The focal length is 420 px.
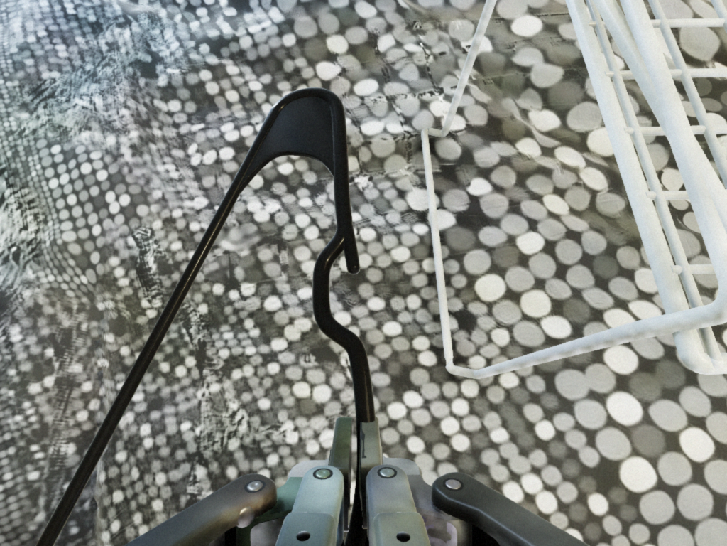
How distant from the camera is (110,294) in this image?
358 mm

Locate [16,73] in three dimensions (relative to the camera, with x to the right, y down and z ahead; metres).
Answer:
(-0.326, -0.187, 0.394)

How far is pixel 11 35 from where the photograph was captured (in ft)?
1.351

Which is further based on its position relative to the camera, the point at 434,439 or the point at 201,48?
the point at 201,48

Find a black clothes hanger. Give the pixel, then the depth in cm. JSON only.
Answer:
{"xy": [308, 132], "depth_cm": 21.8}

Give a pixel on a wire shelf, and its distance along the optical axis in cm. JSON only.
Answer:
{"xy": [664, 278], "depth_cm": 13.2}

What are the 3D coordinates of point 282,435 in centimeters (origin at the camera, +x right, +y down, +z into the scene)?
(-5.8, 11.6, 30.1)

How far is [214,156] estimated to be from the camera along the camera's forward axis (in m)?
0.394

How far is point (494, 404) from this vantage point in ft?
1.006

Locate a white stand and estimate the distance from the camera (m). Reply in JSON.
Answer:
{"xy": [627, 40], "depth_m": 0.147}

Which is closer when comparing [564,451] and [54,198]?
[564,451]

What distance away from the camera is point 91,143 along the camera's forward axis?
36.7 cm

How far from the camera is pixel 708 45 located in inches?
17.17

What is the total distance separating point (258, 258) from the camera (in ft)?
1.145

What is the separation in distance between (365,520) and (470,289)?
22.9 centimetres

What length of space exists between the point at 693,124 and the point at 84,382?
589 millimetres

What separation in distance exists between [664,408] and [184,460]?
1.125 ft

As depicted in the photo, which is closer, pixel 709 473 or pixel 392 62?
pixel 709 473

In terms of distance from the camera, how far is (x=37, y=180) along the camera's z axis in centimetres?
36.1

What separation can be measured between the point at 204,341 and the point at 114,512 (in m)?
0.133
